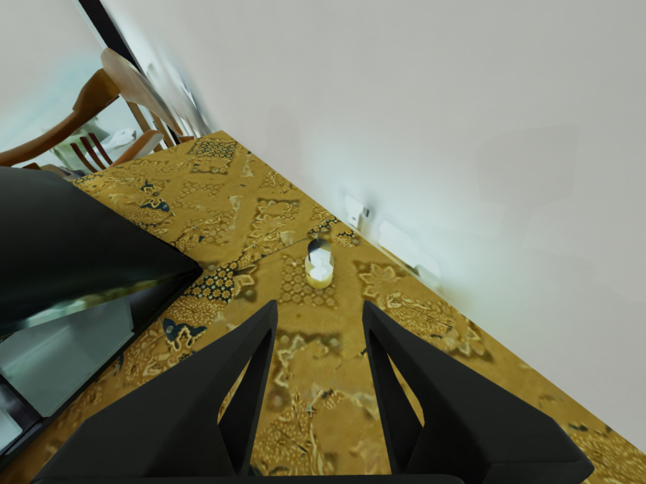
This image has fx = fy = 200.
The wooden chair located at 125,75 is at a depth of 19.4 inches.
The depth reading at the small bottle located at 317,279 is 8.6 inches.
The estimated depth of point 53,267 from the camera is 6.6 inches.
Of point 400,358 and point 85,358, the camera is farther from point 85,358.
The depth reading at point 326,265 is 8.2 inches.
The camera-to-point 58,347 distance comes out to 7.4 inches.
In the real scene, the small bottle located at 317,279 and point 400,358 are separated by 6.2 inches, point to point.
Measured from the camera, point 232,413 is 3.0 inches away.
